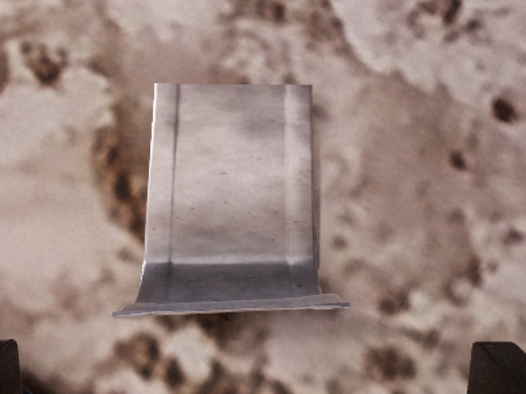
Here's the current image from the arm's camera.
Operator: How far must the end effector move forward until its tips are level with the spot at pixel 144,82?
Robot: The along-axis distance from the fingertips to the spot at pixel 144,82 works out to 5.9 cm.
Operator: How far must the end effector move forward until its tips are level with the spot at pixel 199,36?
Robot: The along-axis distance from the fingertips to the spot at pixel 199,36 works out to 6.6 cm.
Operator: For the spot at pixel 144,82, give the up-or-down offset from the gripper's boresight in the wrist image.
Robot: In gripper coordinates, the vertical delta from the gripper's pointing axis to the spot at pixel 144,82 is 5.8 cm up.
